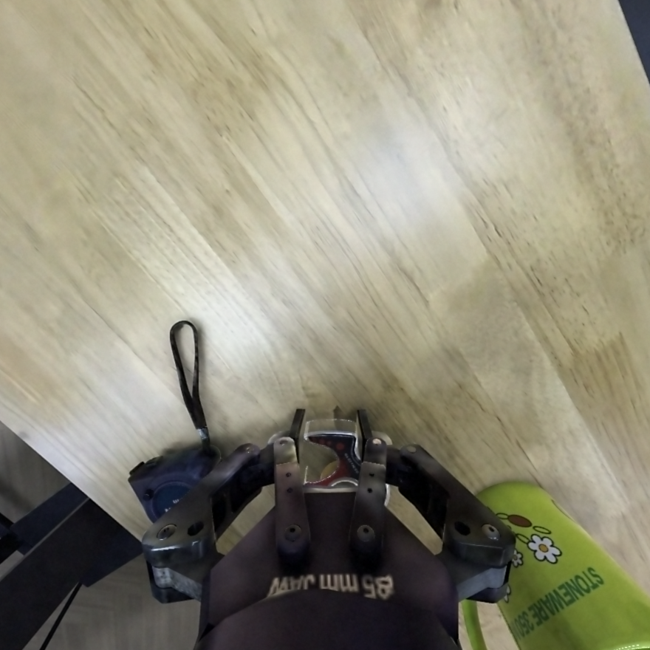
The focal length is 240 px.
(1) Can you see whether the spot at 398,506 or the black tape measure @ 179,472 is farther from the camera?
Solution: The more distant is the spot at 398,506.
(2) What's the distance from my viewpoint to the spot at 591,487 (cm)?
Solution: Approximately 19.2 centimeters.
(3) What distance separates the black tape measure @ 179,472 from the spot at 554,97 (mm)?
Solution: Looks like 344 millimeters.
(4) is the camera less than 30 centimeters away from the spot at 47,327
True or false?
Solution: true
